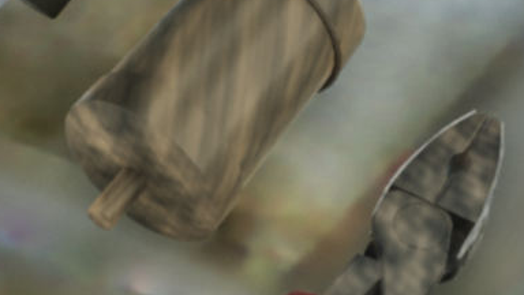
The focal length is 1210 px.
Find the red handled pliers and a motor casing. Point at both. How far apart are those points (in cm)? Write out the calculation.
Red handled pliers: at (448, 217), depth: about 33.1 cm
Motor casing: at (163, 139), depth: about 31.0 cm
Difference in the image plane: about 8.1 cm
Depth difference = 33.1 - 31.0 = 2.1 cm
Distance = sqrt(difference in the image plane^2 + depth difference^2) = sqrt(8.1^2 + 2.1^2) = 8.4 cm
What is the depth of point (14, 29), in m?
0.407
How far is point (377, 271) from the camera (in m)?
0.321
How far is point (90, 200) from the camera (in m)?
0.356
